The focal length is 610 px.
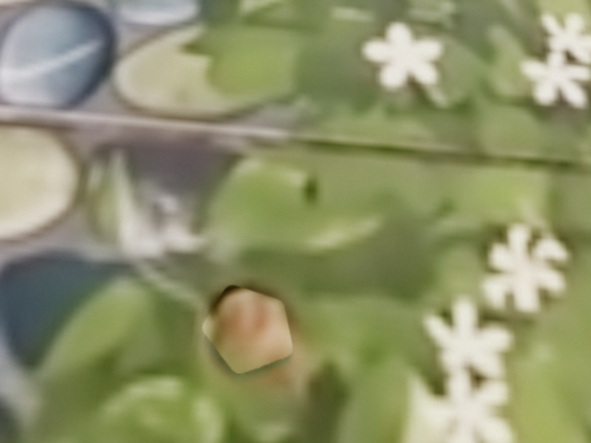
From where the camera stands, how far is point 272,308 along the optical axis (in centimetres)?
14.3

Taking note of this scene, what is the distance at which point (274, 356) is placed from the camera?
139 mm

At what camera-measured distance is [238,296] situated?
5.64 inches

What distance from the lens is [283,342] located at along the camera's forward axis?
14.0 cm

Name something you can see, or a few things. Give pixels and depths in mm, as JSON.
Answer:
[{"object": "tiny pinkish-beige debris", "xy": [251, 336], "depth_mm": 140}]

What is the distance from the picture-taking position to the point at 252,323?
0.462 feet

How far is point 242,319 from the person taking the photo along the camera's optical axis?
141mm

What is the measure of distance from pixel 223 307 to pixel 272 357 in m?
0.02

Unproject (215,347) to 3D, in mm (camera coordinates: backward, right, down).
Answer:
(-139, -18, 29)

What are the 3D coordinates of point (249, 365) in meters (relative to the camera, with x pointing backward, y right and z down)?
(-0.137, -0.010, 0.033)

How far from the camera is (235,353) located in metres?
0.14

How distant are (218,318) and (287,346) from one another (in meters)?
0.02

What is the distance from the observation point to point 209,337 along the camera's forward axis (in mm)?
139
